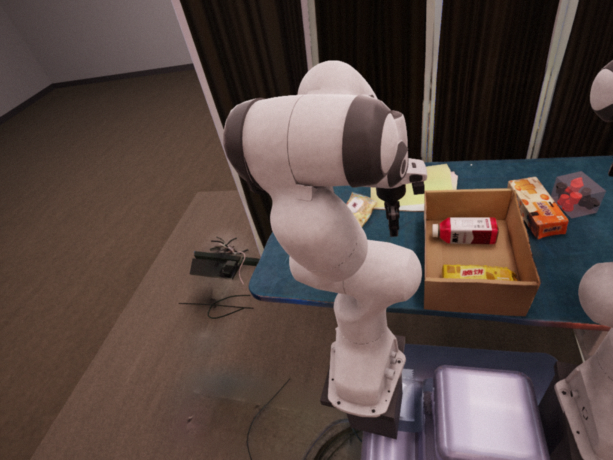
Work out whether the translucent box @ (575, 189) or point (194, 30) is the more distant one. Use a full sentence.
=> Of the translucent box @ (575, 189) and point (194, 30), the more distant from the viewpoint is point (194, 30).
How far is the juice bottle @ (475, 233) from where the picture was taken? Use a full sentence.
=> The distance between the camera and the juice bottle @ (475, 233) comes out to 111.5 centimetres.
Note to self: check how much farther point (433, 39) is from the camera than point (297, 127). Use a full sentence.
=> The depth gap between point (297, 127) and the farther point (433, 39) is 85.9 centimetres.
